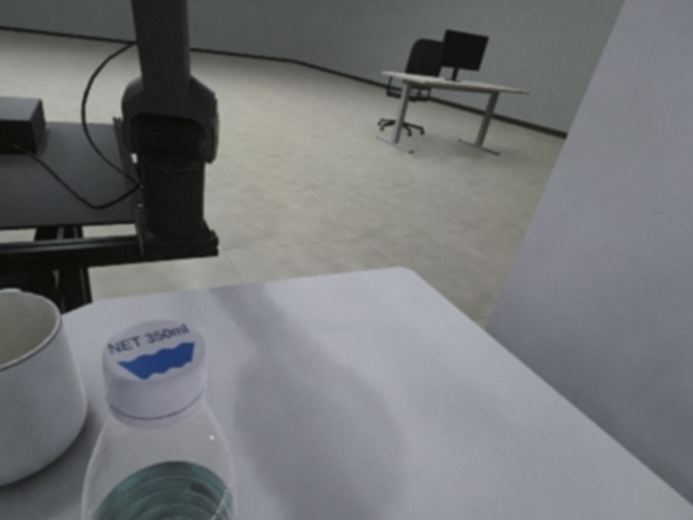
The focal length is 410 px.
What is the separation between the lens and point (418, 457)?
12.67 inches

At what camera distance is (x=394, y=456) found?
31.8 cm

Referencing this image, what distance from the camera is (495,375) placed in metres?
0.427

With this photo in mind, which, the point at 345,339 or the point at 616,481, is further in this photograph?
the point at 345,339

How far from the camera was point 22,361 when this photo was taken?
8.39 inches

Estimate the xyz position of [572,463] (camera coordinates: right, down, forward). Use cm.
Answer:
(17.4, 16.0, 34.9)

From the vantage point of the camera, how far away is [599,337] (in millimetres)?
445

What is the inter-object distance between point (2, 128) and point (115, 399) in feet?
2.803

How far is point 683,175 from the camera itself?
0.378 meters

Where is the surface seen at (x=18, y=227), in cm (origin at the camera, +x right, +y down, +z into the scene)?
(-43.4, -4.3, 50.0)

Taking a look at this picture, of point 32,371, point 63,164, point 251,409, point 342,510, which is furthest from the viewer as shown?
point 63,164

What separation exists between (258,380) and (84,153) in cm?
71.5

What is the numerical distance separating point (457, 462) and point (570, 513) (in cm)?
7.7

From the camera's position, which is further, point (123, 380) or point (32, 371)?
point (32, 371)

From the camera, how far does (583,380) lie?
18.14 inches

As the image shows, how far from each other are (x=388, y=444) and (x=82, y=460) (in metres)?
0.219

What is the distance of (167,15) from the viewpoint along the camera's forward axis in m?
0.336

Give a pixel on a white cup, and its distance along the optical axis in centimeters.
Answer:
(15, 342), 27.8 centimeters
